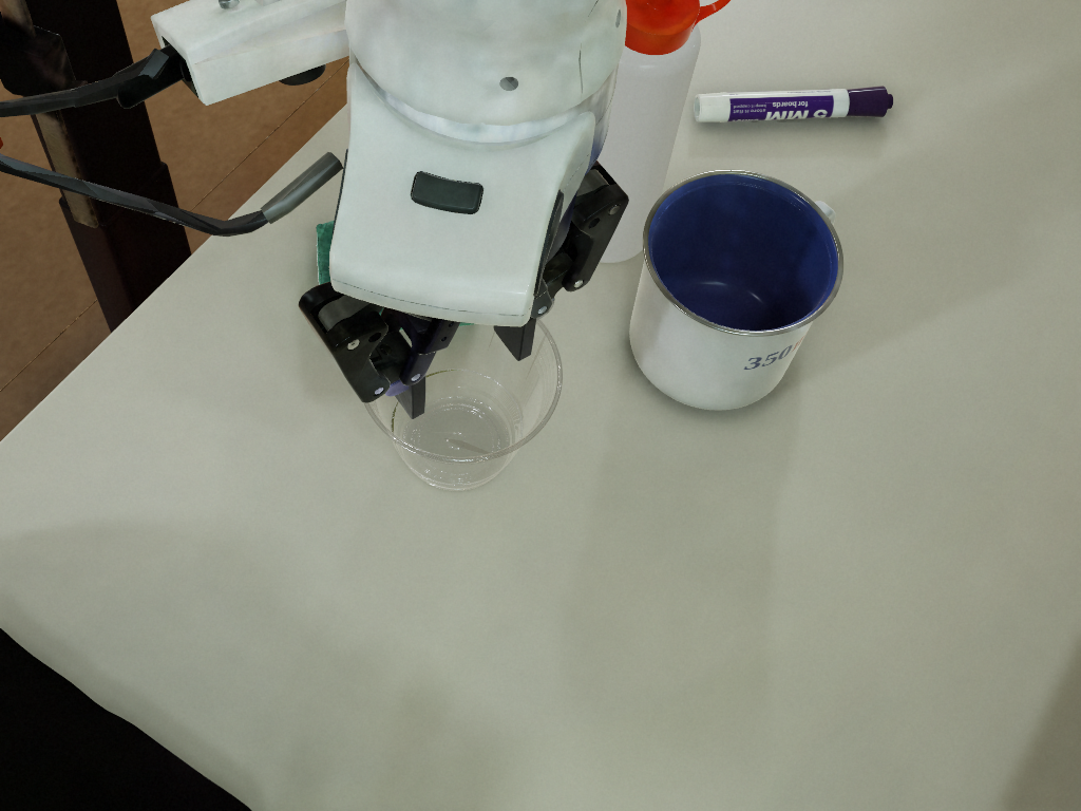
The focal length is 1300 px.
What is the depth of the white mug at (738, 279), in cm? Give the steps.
Real size ≈ 12.2 cm
Edge pixels: (720, 409), (754, 172)
Size in pixels = √((754 − 720)² + (409 − 172)²) = 239 px
Depth = focal length × real size / size in pixels = 1300 × 12.2 / 239 = 66.4 cm
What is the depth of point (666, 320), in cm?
63.4
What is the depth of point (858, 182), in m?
0.77
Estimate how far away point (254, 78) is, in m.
0.45
